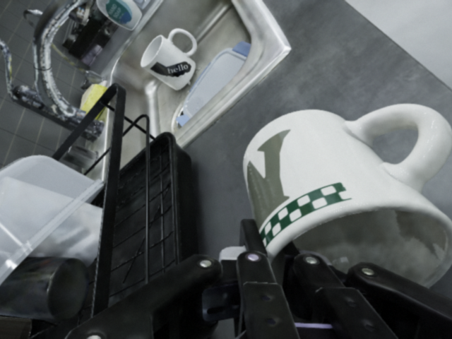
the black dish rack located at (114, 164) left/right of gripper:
left
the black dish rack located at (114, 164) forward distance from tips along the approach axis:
0.089 meters
